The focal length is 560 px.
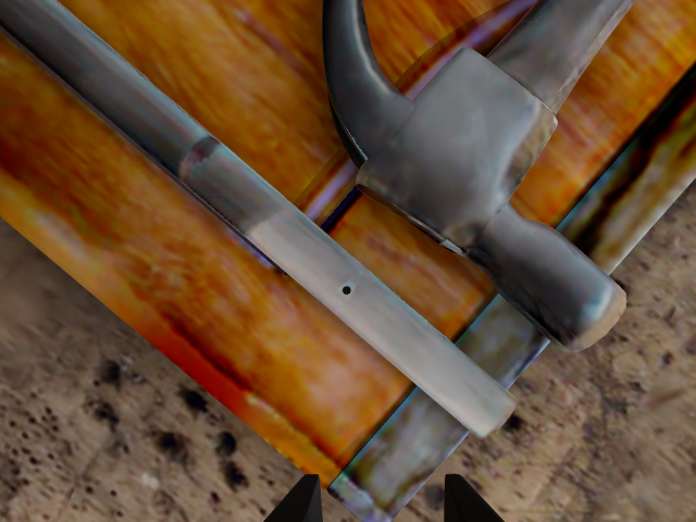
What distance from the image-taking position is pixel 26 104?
185mm

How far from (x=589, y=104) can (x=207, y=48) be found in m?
0.128

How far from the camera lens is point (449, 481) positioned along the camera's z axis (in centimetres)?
10.2

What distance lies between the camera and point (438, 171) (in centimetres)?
15.8

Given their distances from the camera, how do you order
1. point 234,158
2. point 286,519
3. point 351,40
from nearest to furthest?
point 286,519 → point 351,40 → point 234,158

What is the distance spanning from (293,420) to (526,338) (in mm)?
83

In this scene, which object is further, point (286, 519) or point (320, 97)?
point (320, 97)

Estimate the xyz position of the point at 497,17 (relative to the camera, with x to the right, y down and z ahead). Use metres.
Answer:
(0.050, -0.081, 0.185)

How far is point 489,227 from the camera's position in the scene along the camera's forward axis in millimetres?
162

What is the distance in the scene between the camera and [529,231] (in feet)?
0.538

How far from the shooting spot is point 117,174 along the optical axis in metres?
0.186

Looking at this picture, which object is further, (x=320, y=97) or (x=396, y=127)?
(x=320, y=97)

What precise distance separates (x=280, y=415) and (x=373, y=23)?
13.5cm

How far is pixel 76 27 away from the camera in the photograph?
17.8cm

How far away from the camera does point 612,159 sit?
0.185 meters

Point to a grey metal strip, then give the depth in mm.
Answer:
(423, 346), 180 mm

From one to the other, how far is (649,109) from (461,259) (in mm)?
79

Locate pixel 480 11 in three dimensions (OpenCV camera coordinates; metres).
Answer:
(0.043, -0.082, 0.183)
